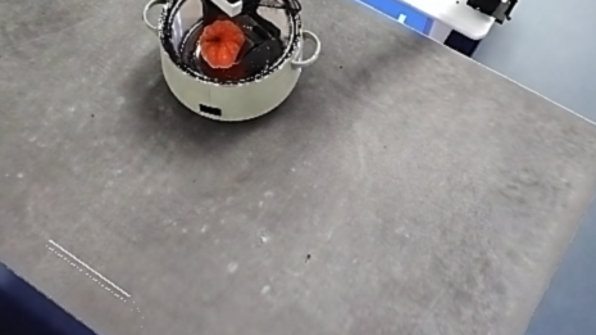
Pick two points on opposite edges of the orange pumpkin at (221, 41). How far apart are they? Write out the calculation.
Actual span: about 8.0 cm
Edge pixels: (221, 20), (221, 68)
Apparent span = 68 - 20 = 48 px
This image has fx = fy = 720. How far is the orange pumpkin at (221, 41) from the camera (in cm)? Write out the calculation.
Depth = focal length * actual span / apparent span = 720 * 8.0 / 48 = 120.0 cm
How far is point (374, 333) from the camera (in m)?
1.10
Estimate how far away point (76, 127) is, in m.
1.26
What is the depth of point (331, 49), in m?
1.35
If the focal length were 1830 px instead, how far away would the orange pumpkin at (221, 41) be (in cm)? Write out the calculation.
Depth = focal length * actual span / apparent span = 1830 * 8.0 / 48 = 305.0 cm
